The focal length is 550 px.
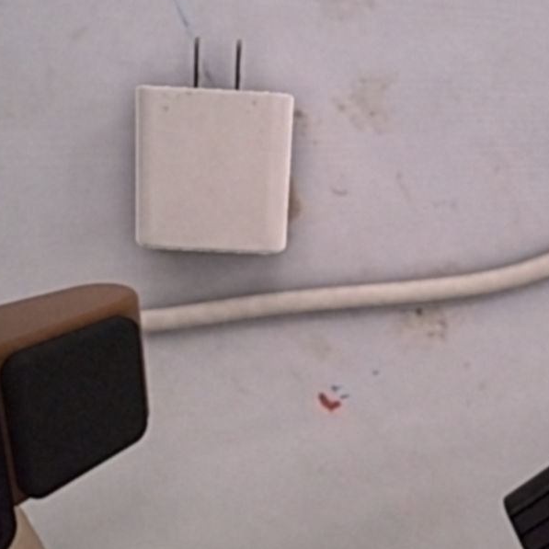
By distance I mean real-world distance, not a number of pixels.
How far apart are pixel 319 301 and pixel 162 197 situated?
0.07 m

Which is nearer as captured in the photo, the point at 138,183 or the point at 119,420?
the point at 119,420

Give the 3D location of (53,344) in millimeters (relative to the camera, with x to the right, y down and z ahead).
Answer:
(-30, 10, 77)

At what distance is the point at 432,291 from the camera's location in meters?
0.19

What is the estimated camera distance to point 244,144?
16.0cm

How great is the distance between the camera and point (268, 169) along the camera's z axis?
0.16 m

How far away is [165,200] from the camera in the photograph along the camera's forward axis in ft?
0.54

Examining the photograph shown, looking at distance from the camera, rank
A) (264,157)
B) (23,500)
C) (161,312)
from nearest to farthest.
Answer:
(23,500), (264,157), (161,312)

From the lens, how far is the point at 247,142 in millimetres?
160

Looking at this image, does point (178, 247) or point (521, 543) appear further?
point (178, 247)

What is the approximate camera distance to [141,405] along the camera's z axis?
9.0 centimetres

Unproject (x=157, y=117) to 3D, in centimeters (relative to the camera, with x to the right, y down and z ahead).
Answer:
(-3.4, -4.6, 15.9)

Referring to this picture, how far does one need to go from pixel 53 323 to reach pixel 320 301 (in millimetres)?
122

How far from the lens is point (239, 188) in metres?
0.16

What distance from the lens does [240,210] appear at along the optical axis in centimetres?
16.5
